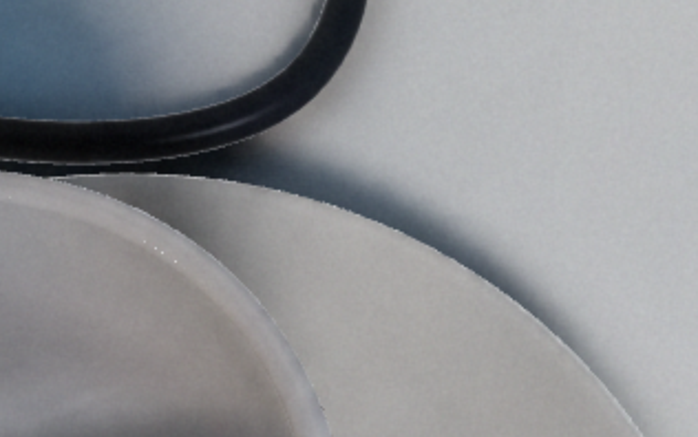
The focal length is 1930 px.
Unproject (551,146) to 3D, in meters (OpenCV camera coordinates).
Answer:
(0.035, -0.013, 0.337)

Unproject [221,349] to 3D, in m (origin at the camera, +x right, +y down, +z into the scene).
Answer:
(-0.014, 0.015, 0.219)

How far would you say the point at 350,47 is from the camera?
1.131 feet

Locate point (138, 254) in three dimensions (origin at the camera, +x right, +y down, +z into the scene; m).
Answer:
(-0.023, 0.004, 0.214)

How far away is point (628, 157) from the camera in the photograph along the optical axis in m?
0.335

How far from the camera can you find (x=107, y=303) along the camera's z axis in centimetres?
23.1

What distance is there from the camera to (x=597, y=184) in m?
0.333

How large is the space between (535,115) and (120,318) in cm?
12.6

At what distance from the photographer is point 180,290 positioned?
214 millimetres

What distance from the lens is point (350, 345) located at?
30.9cm

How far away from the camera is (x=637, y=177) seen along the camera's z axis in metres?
0.333

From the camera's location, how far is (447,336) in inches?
11.92

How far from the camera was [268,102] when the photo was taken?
0.336 m
